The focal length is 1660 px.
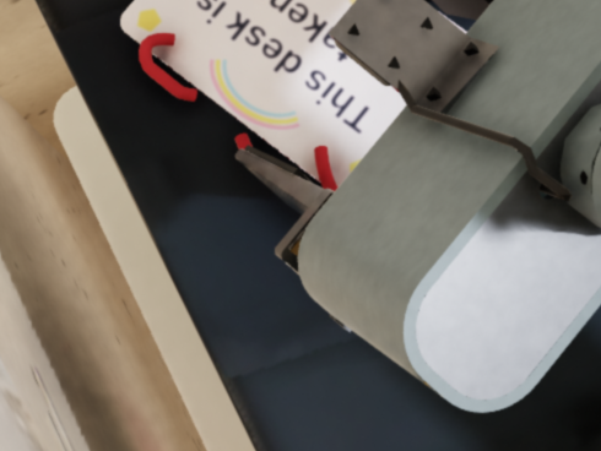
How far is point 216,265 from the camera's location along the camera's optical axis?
0.634 meters

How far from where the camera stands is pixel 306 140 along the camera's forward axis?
25.10 inches

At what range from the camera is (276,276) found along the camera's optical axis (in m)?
0.631

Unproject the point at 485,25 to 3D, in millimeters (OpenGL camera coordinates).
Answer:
(57, 62, -518)

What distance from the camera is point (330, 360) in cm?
62.3

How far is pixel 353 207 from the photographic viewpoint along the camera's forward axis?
0.501 metres

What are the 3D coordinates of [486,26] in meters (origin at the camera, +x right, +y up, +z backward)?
(0.058, 0.062, -0.517)

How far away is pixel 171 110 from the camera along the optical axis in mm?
648

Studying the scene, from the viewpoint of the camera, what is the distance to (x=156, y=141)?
646 mm

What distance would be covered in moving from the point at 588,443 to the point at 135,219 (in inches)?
17.36

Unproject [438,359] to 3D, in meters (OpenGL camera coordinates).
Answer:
(0.037, -0.036, -0.450)

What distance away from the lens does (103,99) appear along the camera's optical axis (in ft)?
2.136

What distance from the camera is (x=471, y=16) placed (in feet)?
2.011
